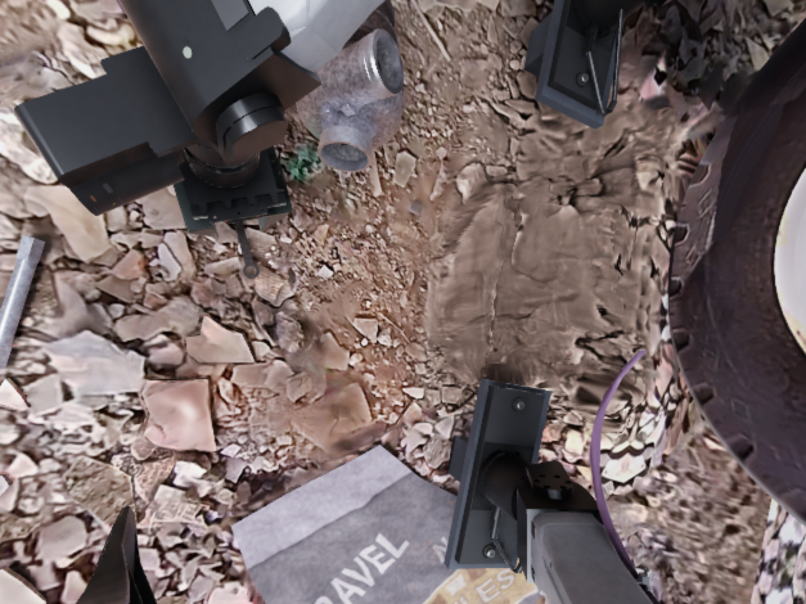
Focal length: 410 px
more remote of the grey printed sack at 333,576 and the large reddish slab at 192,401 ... The grey printed sack.
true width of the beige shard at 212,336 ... 43 mm.
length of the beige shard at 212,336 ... 61 mm.
